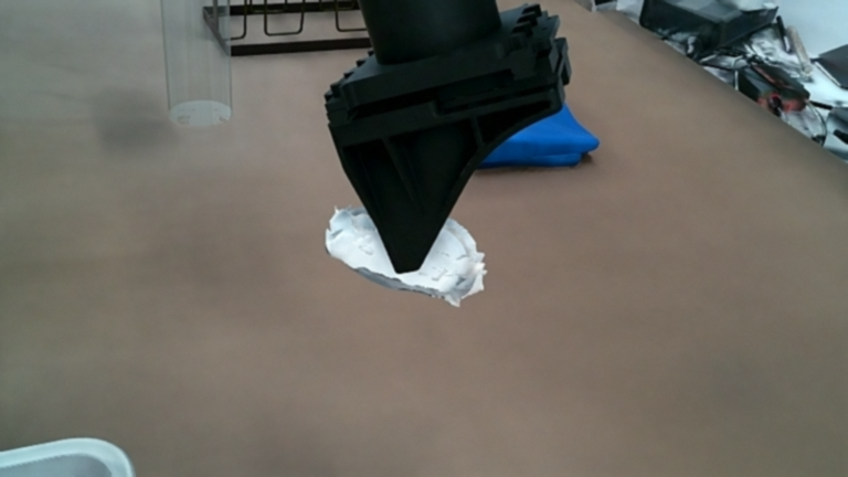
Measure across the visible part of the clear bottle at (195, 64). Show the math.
True size ≈ 5.8 cm
Edges: (164, 65), (230, 63)
Size in pixels = √((230 - 164)² + (65 - 63)²) = 66 px
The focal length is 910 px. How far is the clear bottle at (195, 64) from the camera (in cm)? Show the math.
Distance from the camera = focal length × true size / size in pixels = 910 × 5.8 / 66 = 80.0 cm
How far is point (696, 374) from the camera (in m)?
0.613
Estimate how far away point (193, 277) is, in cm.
64.9
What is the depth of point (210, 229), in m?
0.705
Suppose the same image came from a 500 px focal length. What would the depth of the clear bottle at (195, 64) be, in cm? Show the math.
Distance from the camera = focal length × true size / size in pixels = 500 × 5.8 / 66 = 43.9 cm
